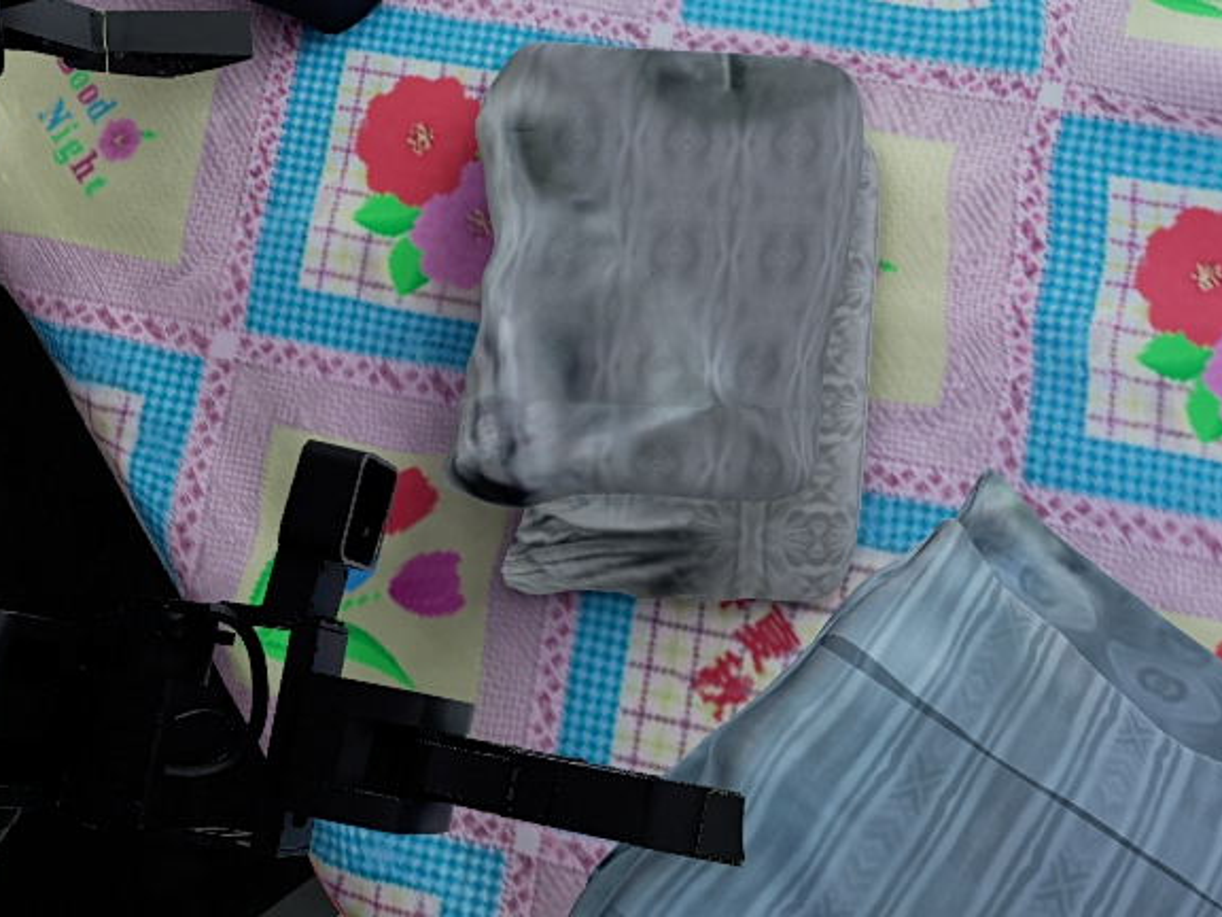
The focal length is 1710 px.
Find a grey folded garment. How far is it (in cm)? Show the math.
Pixel: (616, 336)
Opposite edges: (644, 598), (680, 51)
Size in the image = √((680 − 644)² + (598 − 51)²) = 548 px
True size ≈ 31.5 cm
Distance = focal length × true size ÷ size in the image = 1710 × 31.5 ÷ 548 = 98.3 cm
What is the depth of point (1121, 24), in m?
1.001
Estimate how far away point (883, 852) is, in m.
0.640
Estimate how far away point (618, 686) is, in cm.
95.2
